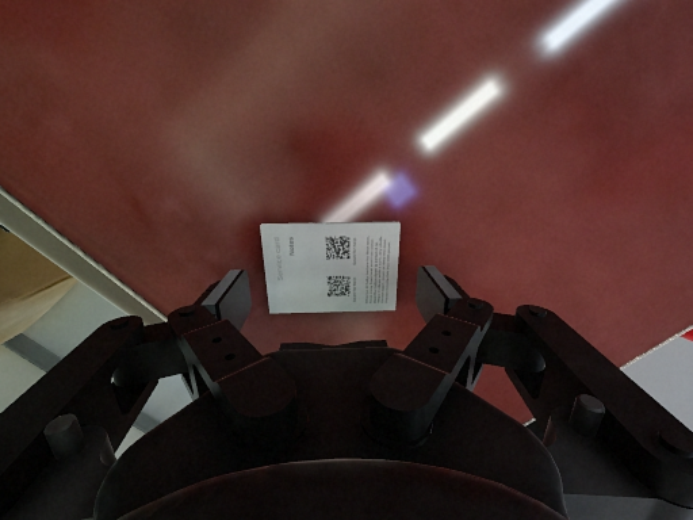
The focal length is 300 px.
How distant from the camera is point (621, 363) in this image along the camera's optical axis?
19.8 centimetres

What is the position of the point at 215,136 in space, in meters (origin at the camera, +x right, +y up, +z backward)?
(-0.061, 0.058, -0.142)

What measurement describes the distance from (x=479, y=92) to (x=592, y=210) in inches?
3.47

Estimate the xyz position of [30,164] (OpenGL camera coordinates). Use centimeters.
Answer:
(-14.8, 4.5, -14.3)

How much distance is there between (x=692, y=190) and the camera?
0.159 metres

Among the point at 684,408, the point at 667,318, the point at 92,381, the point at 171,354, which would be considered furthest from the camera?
the point at 684,408

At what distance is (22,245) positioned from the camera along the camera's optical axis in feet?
2.656

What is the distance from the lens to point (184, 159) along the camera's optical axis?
14.5 centimetres

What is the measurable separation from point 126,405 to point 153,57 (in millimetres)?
136

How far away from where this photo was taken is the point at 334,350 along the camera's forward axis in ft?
0.277

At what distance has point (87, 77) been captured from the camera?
0.132 metres

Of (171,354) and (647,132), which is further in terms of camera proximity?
(647,132)

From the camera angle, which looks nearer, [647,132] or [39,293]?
[647,132]

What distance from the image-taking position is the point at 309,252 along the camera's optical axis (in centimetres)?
15.8

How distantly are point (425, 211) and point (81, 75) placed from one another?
0.546 feet

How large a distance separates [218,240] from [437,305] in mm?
113

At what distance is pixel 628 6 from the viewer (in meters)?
0.130
